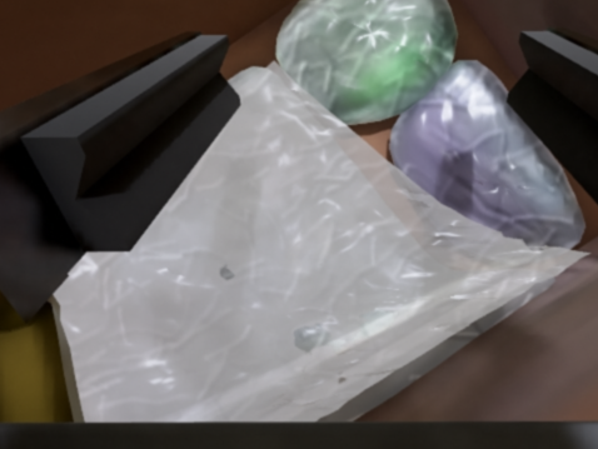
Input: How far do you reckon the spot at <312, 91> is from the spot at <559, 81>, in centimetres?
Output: 11.1 cm
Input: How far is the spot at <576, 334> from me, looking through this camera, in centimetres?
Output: 12.9 cm
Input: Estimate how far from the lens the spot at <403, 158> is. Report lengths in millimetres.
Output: 170 mm
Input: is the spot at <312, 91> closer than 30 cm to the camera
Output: yep
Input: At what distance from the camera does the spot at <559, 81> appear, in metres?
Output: 0.077 m
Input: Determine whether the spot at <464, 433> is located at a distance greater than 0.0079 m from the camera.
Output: yep
